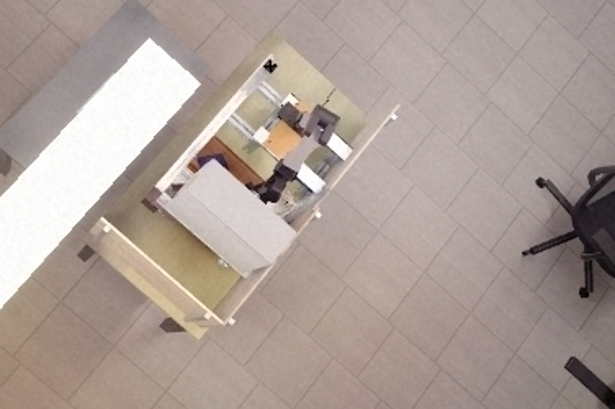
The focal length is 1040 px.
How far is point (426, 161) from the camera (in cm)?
512.5
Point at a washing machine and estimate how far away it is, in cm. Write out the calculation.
Pixel: (200, 200)
Endpoints: (188, 181), (276, 259)
Apparent span = sqrt((276 - 188)^2 + (259 - 181)^2) = 118 px
Actual span ≈ 38.9 cm
Distance from the camera = focal length * actual span / apparent span = 1040 * 38.9 / 118 = 342.8 cm
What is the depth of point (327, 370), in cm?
482.2
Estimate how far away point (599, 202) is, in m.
4.487
